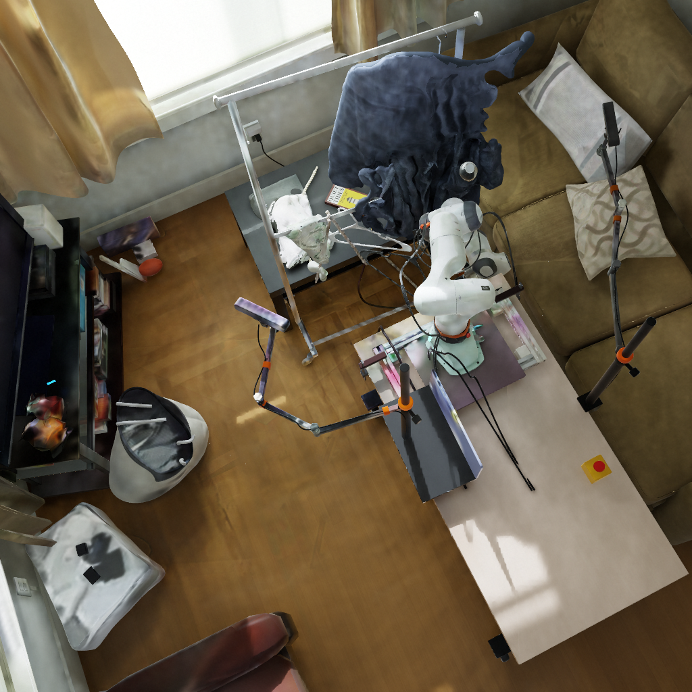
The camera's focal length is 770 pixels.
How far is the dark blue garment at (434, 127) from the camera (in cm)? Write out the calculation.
True size ≈ 54.5 cm
Edge pixels: (338, 106), (497, 142)
Apparent size = √((497 − 338)² + (142 − 106)²) = 163 px
Distance from the camera = focal length × true size ÷ apparent size = 770 × 54.5 ÷ 163 = 257.5 cm
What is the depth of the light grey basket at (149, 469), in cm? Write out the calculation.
True size ≈ 38.3 cm
Edge pixels: (114, 442), (204, 452)
Apparent size = √((204 − 114)² + (452 − 442)²) = 91 px
Distance from the camera = focal length × true size ÷ apparent size = 770 × 38.3 ÷ 91 = 324.1 cm
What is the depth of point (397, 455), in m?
3.406
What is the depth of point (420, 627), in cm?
314.5
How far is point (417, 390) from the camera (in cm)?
268.8
